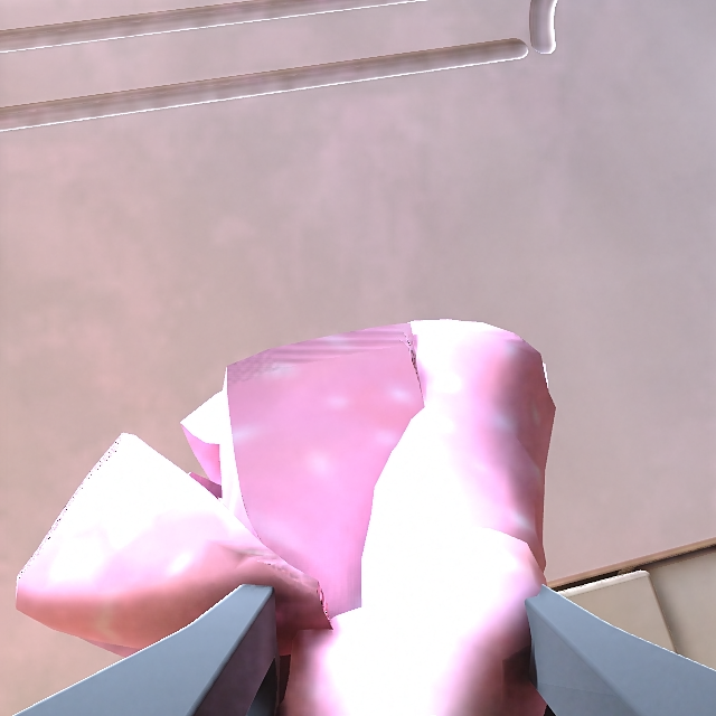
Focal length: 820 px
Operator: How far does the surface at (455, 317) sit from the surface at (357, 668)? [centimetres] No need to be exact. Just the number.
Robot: 28
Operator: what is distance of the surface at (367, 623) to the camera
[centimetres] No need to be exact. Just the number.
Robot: 11
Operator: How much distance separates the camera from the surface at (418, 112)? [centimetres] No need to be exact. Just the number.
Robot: 41
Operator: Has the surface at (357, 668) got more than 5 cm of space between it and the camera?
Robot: Yes.
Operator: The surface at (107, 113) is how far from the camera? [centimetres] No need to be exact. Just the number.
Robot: 39
